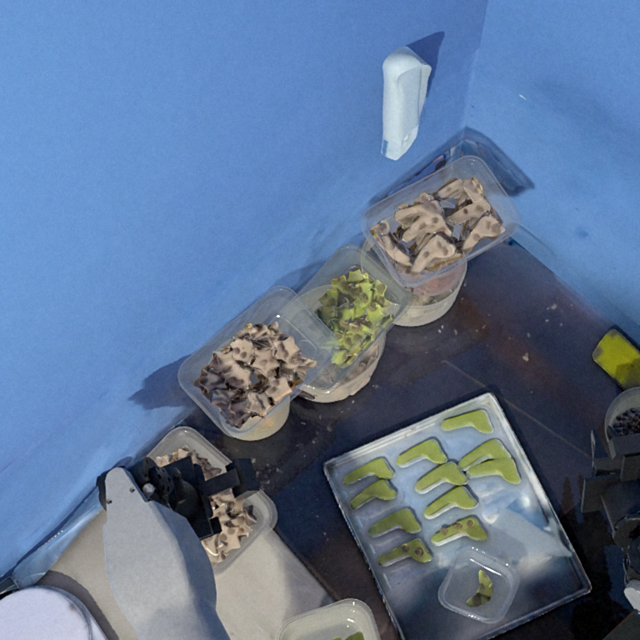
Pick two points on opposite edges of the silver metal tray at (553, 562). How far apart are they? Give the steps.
Physical span ≈ 30.6 cm
Edges: (410, 425), (504, 631)
Apparent span = √((504 − 410)² + (631 − 425)²) = 226 px
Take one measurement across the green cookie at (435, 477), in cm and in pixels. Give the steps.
Physical span ≈ 6.2 cm
Edges: (418, 481), (462, 472)
Apparent span = √((462 − 418)² + (481 − 472)²) = 45 px
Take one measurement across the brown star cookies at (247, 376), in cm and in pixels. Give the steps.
Physical span ≈ 13.4 cm
Edges: (215, 405), (293, 337)
Apparent span = √((293 − 215)² + (405 − 337)²) = 103 px
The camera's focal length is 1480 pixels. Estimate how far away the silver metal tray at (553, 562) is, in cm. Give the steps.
Distance from the camera = focal length × physical span ÷ apparent span = 1480 × 30.6 ÷ 226 = 200.4 cm
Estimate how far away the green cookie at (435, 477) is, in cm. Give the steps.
Distance from the camera = focal length × physical span ÷ apparent span = 1480 × 6.2 ÷ 45 = 203.9 cm
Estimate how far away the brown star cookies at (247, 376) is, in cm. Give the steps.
Distance from the camera = focal length × physical span ÷ apparent span = 1480 × 13.4 ÷ 103 = 192.5 cm
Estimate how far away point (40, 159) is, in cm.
125.3
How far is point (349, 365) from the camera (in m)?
2.005
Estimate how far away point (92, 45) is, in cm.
118.5
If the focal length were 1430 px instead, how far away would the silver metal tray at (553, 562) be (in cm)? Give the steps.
Distance from the camera = focal length × physical span ÷ apparent span = 1430 × 30.6 ÷ 226 = 193.6 cm
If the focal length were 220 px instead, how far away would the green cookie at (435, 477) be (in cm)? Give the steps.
Distance from the camera = focal length × physical span ÷ apparent span = 220 × 6.2 ÷ 45 = 30.3 cm
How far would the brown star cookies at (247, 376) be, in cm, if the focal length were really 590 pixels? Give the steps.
Distance from the camera = focal length × physical span ÷ apparent span = 590 × 13.4 ÷ 103 = 76.8 cm
